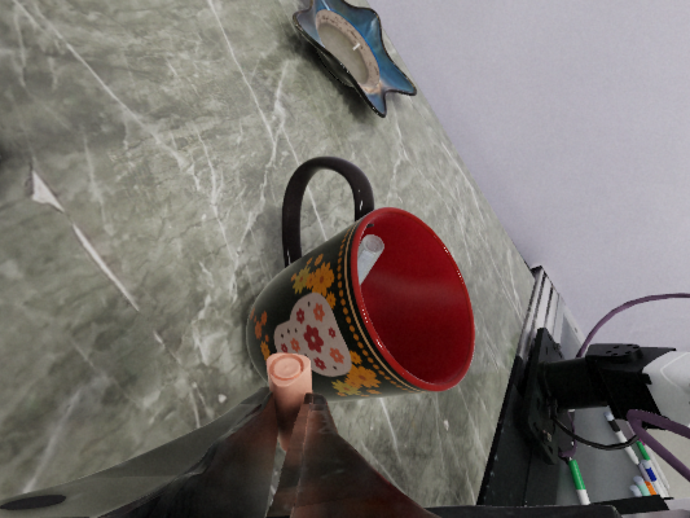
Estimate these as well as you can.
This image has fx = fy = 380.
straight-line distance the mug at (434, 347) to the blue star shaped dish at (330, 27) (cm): 44.7
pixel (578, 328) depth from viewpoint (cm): 76.8
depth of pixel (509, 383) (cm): 51.1
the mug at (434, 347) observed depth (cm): 24.9
